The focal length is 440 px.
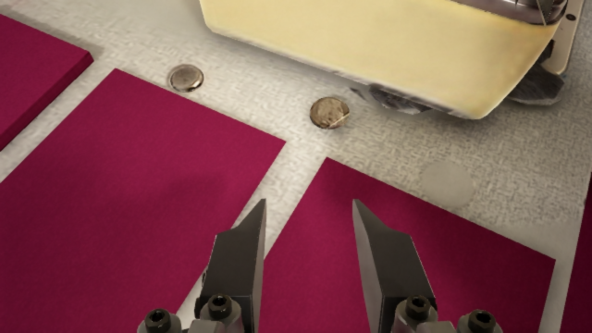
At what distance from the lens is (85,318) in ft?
0.628

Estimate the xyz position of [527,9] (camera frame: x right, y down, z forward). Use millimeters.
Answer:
(94, -64, 177)

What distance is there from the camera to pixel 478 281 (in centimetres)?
19.9

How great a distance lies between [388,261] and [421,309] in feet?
0.073

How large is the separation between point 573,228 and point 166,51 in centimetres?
25.3

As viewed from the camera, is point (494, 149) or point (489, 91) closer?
point (489, 91)

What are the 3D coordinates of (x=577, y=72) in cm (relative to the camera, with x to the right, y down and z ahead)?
(17.4, -5.8, 26.9)

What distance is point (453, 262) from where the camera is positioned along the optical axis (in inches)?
8.01

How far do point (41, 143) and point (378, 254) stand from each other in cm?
20.6

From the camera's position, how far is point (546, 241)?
212 mm

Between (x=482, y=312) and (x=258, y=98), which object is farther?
(x=258, y=98)

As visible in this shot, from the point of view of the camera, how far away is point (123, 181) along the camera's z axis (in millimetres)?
227

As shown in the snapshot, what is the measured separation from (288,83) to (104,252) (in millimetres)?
139

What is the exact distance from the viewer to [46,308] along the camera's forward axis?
0.194 m

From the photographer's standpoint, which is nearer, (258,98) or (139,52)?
(258,98)

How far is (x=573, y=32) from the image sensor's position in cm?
28.5

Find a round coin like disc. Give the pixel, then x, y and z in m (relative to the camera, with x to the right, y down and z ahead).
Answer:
(334, 118), at (0.022, -0.027, 0.245)

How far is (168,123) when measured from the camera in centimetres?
24.6
